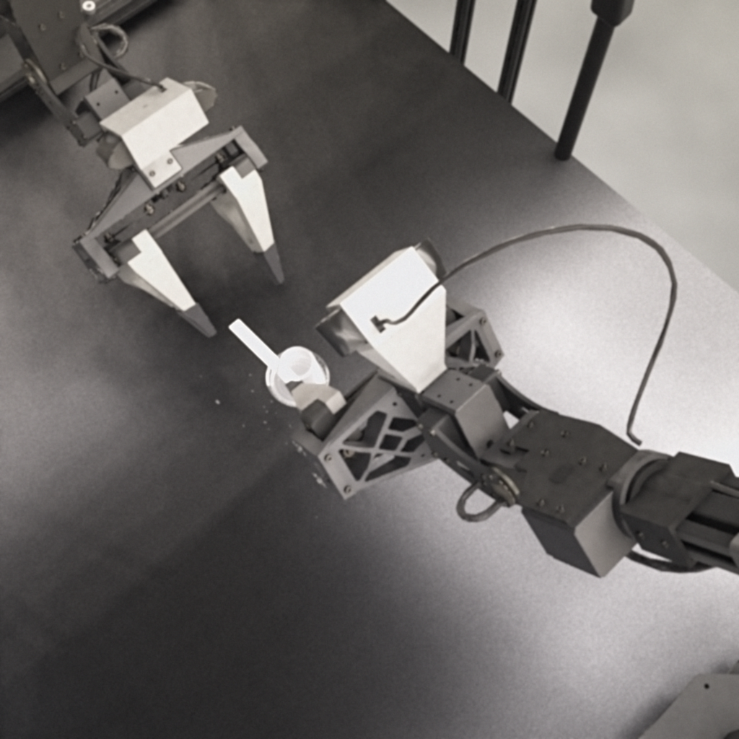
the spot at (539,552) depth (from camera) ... 858 mm
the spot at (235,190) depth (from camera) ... 833 mm
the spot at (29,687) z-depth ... 804 mm
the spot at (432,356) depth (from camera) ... 675 mm
